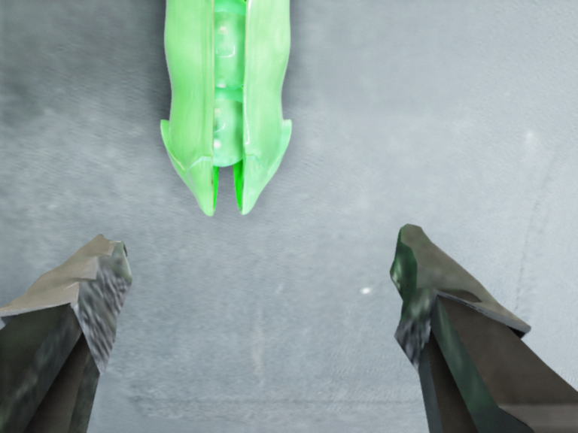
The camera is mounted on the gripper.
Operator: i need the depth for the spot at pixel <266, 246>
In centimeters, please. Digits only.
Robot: 20.2
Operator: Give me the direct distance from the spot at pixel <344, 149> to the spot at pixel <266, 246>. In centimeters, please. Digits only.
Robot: 4.5
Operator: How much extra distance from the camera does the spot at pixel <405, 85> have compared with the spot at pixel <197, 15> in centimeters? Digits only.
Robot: 4.2
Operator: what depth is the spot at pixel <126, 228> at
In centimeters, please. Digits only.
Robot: 19.4
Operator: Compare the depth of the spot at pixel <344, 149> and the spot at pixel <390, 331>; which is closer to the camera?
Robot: spot at pixel <344, 149>
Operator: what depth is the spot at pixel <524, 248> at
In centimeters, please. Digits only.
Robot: 21.1
